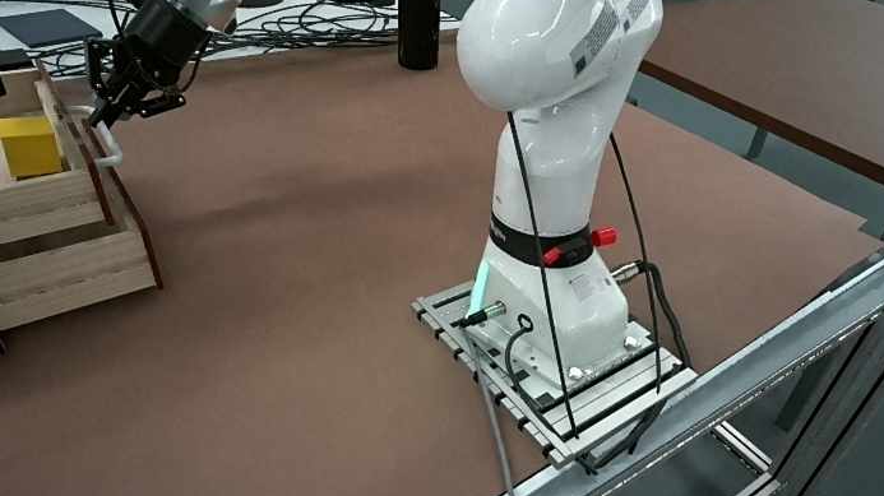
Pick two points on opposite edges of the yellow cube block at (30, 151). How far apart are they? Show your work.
Actual span ~ 6.6 cm
Edge pixels: (27, 117), (33, 174)
Span in the image = sqrt((33 - 27)**2 + (174 - 117)**2) = 57 px
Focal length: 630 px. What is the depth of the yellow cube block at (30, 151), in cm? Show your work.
Distance from the camera = focal length * actual span / span in the image = 630 * 6.6 / 57 = 72.9 cm
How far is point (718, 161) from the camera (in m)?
1.22
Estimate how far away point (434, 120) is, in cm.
124.3
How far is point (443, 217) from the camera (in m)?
0.97
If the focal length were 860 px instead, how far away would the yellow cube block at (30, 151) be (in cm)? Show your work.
Distance from the camera = focal length * actual span / span in the image = 860 * 6.6 / 57 = 99.6 cm
